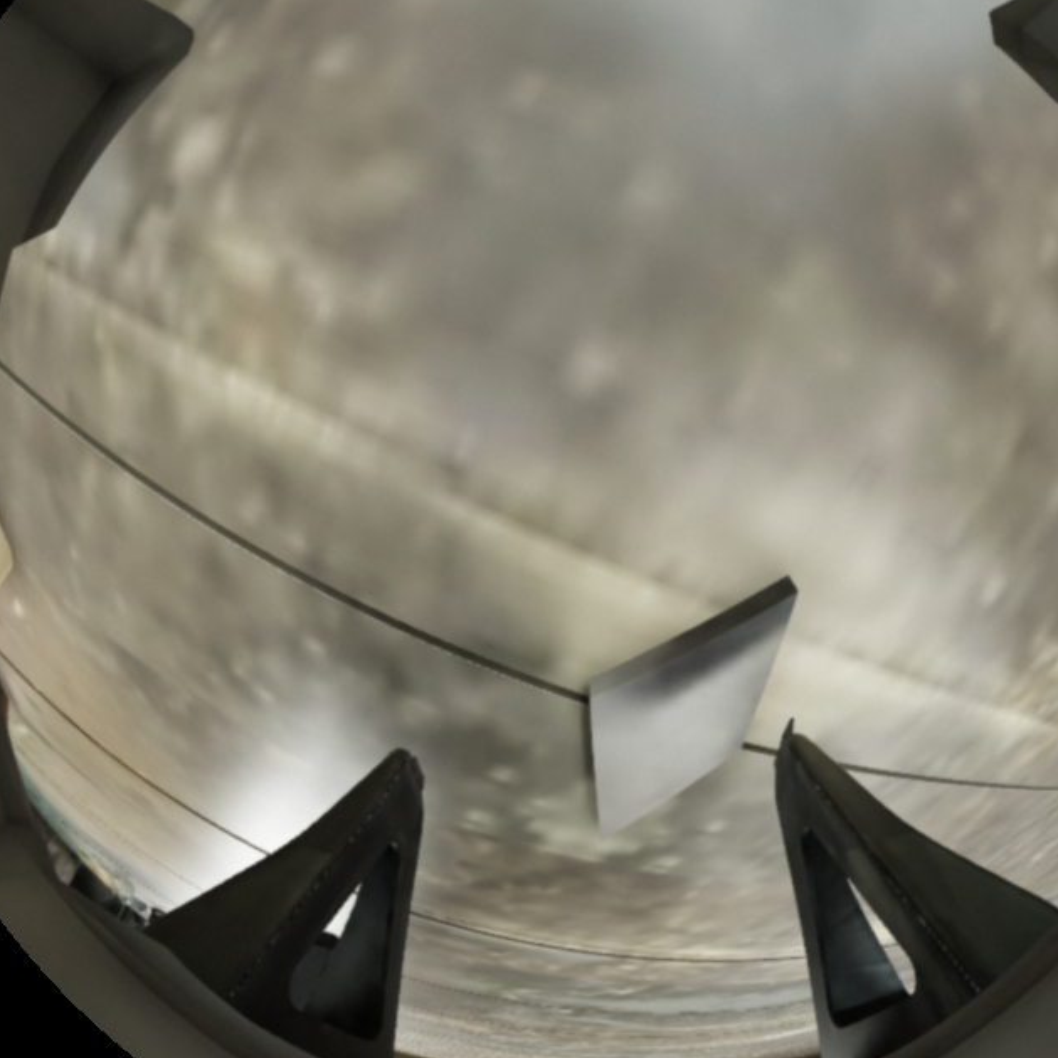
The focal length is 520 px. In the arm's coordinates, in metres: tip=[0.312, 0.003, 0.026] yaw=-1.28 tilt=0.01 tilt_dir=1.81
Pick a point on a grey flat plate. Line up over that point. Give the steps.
Grey flat plate: at (641, 757)
Spot straight below the gripper: (598, 740)
Error right in the image ≈ 0.009 m
Error up in the image ≈ -0.007 m
Image right, in the arm's axes = (cos(yaw), sin(yaw)) = (cos(-1.28), sin(-1.28)) = (0.287, -0.958)
Image up, in the arm's axes = (-sin(yaw), cos(yaw)) = (0.958, 0.287)
Move = error right · image right + error up · image up = 0.009 · (0.287, -0.958) + (-0.007) · (0.958, 0.287) = (-0.004, -0.011) m
Target = tip + move = (0.312, 0.003) + (-0.004, -0.011) = (0.308, -0.008) m
Distance to move = √((-0.004)² + (-0.011)²) = 0.012 m
Already lined up (within 0.02 m)? 0.012 < 0.02, so yes
